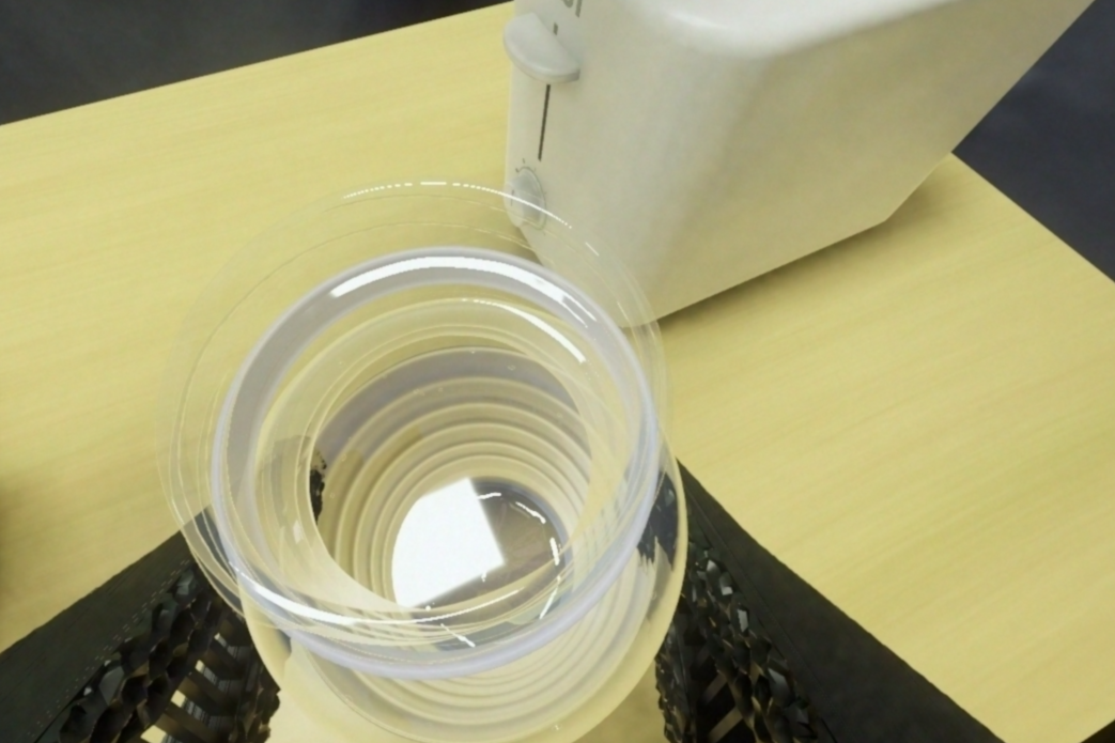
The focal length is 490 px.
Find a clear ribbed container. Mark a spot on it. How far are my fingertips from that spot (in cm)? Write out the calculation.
Where the fingertips would meet: at (473, 454), depth ≈ 11.0 cm
Clear ribbed container: at (402, 312), depth ≈ 6.1 cm
Ahead = object depth - fingertip depth = 6.1 - 11.0 = -4.9 cm
Right of the fingertips ≈ -0.6 cm
Down from the fingertips ≈ -2.7 cm
Total distance = √(ahead² + right² + down²) = √((-4.9)² + (-0.6)² + (-2.7)²) = 5.6 cm
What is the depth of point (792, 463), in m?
0.251
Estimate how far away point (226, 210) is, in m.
0.330
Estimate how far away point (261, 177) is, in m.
0.344
